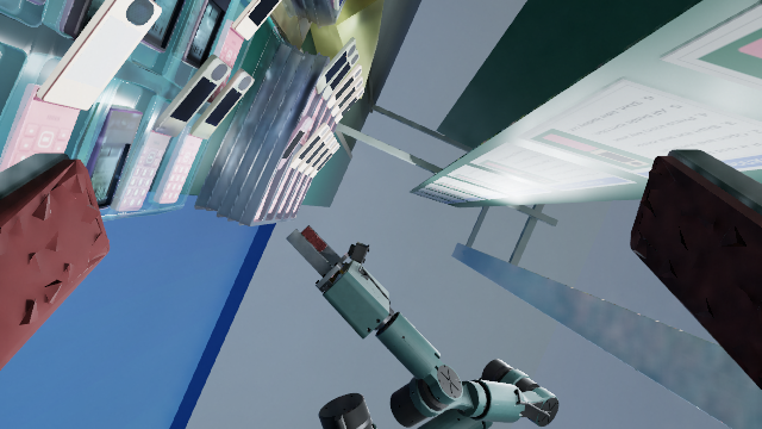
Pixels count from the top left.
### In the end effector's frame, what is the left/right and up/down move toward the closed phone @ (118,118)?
9.5 in left; 3.8 in down.

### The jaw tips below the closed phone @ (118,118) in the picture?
Yes.

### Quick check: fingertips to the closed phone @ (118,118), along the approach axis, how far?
14.3 in.

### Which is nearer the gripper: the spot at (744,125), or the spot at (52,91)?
The spot at (52,91).

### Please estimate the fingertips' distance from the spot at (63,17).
15.0 in.

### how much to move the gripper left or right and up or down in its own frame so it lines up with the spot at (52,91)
9.4 in left; 2.0 in down.

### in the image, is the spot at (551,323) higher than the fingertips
No.

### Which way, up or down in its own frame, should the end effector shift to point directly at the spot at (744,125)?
Down.

